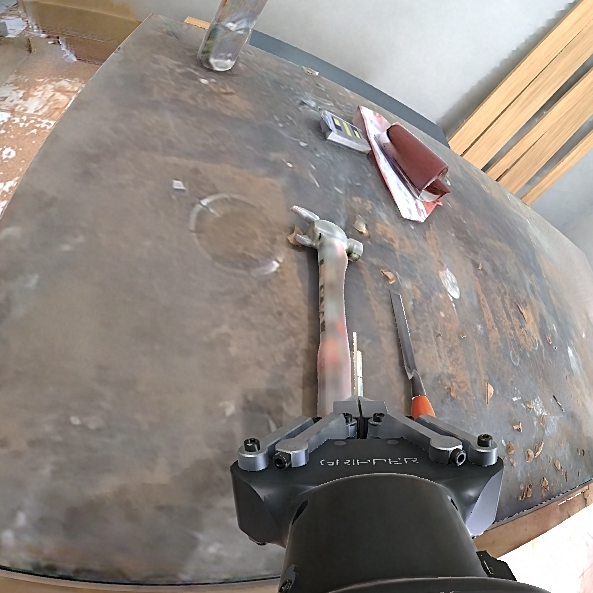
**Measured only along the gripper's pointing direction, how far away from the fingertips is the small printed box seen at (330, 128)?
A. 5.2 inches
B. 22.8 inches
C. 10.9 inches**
C.

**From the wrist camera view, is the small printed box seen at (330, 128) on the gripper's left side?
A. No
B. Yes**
B.

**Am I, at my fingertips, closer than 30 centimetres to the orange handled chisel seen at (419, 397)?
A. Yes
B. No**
A.

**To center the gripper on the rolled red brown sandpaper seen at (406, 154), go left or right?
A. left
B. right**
B.

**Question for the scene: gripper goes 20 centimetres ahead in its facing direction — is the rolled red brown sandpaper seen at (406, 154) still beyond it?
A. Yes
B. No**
A.

